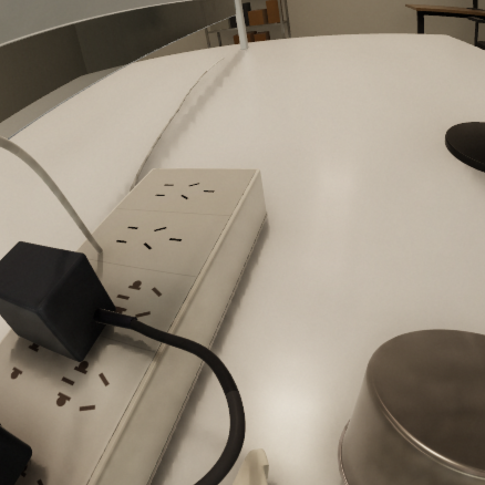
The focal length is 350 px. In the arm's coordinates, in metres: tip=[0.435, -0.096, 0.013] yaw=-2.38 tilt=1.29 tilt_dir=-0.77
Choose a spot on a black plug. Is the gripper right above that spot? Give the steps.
Black plug: at (32, 291)
Going straight down, the gripper lands at: (303, 462)
Error right in the image ≈ -0.086 m
Error up in the image ≈ 0.033 m
Image right, in the arm's axes = (cos(yaw), sin(yaw)) = (cos(-2.38), sin(-2.38)) = (-0.724, -0.690)
Image up, in the arm's axes = (-sin(yaw), cos(yaw)) = (0.690, -0.724)
Move = error right × image right + error up × image up = -0.086 × (-0.724, -0.690) + 0.033 × (0.690, -0.724) = (0.085, 0.035) m
Target = tip + move = (0.435, -0.096) + (0.085, 0.035) = (0.520, -0.061) m
Distance to move = √(0.085² + 0.035²) = 0.092 m
Lined up (within 0.02 m)? 0.092 ≥ 0.02, so no
